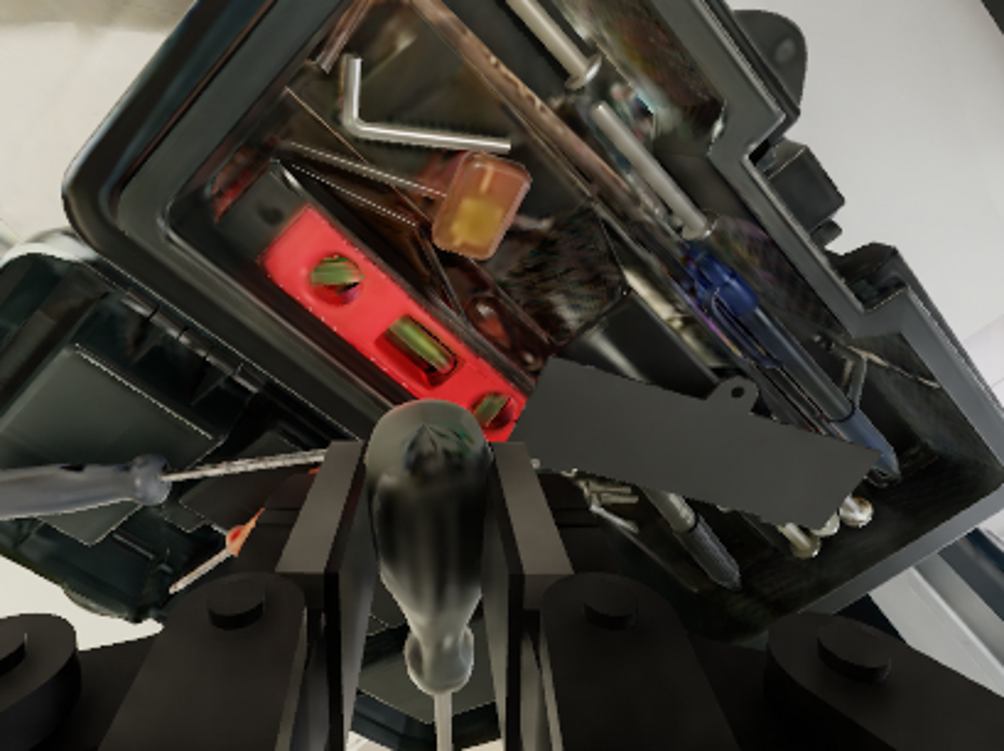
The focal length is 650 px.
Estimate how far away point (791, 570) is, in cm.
26.8
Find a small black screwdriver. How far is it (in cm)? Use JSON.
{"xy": [408, 533], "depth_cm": 8.7}
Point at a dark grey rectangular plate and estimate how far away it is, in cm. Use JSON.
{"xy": [764, 460], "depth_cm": 18.6}
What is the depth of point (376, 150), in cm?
18.5
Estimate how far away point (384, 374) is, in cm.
20.9
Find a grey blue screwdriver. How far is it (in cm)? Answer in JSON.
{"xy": [150, 474], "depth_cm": 22.3}
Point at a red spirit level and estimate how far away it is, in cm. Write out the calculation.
Location: (310, 249)
Endpoints: (348, 342), (413, 269)
Span in pixels = √((413 − 348)² + (342 − 269)²) = 98 px
Physical span ≈ 3.0 cm
Depth = focal length × physical span ÷ span in pixels = 650 × 3.0 ÷ 98 = 19.9 cm
